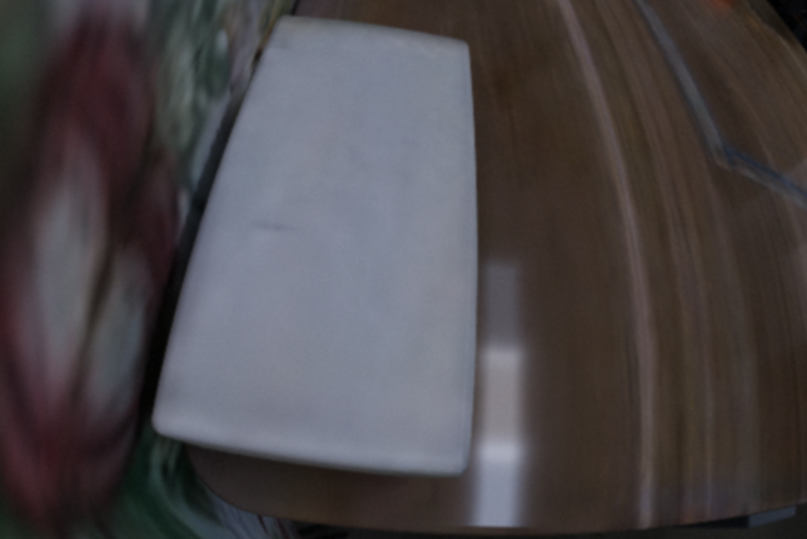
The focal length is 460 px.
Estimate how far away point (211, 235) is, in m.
0.106
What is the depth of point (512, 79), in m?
0.206
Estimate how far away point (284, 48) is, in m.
0.132
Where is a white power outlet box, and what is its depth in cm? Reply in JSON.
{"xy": [287, 357], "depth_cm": 9.7}
